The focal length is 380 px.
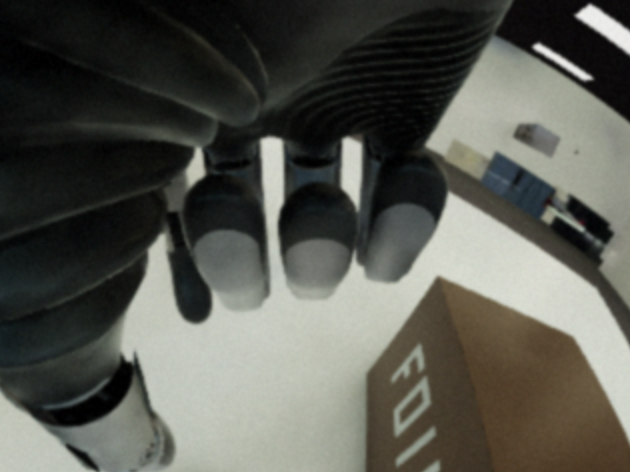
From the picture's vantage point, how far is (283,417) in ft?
0.54

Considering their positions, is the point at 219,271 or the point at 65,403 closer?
the point at 65,403

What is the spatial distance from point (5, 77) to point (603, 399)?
0.23 metres

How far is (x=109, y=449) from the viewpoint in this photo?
46 millimetres

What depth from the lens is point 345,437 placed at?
0.551ft

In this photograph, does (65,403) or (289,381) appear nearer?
(65,403)

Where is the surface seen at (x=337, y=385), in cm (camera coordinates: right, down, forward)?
(1.3, 8.1, 19.7)

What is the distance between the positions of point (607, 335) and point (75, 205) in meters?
0.67

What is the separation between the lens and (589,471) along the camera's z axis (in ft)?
0.31

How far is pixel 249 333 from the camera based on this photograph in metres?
0.20

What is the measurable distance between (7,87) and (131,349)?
17.4cm

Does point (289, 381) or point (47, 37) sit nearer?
point (47, 37)

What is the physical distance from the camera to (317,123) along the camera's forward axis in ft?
0.22

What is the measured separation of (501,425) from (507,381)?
26 mm

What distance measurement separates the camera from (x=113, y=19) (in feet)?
0.04

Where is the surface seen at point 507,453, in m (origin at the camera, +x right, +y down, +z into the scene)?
(0.060, 0.064, 0.093)

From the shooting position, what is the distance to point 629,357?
43.5cm
